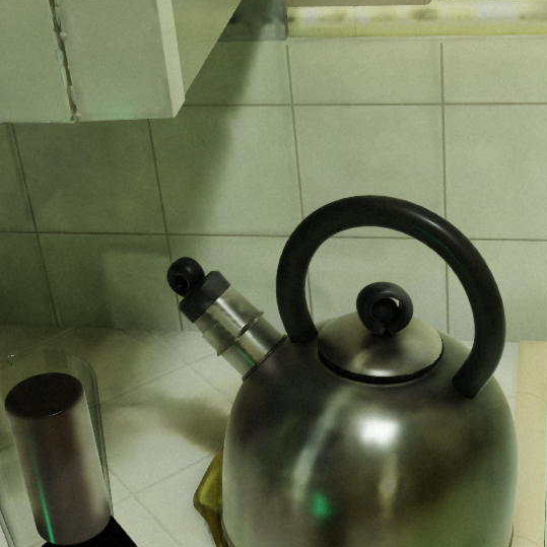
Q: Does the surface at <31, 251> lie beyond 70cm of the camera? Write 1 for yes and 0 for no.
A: 1
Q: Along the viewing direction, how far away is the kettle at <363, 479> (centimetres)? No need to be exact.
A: 71
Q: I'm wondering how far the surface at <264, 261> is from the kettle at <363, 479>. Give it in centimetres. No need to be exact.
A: 32
